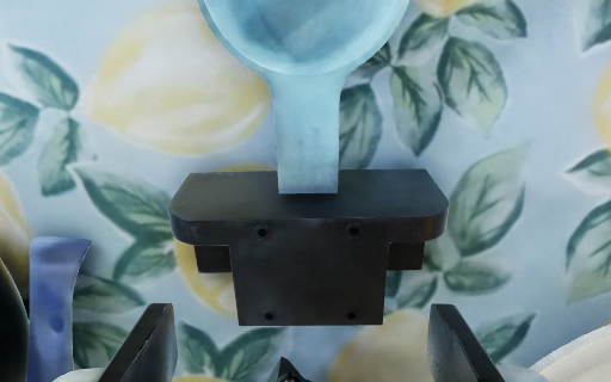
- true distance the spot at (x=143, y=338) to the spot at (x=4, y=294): 4.5 inches.
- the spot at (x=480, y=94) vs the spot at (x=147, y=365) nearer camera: The spot at (x=147, y=365).
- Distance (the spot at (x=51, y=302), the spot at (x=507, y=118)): 8.2 inches.
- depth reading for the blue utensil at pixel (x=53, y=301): 7.0 inches.
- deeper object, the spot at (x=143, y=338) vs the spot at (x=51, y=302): The spot at (x=51, y=302).
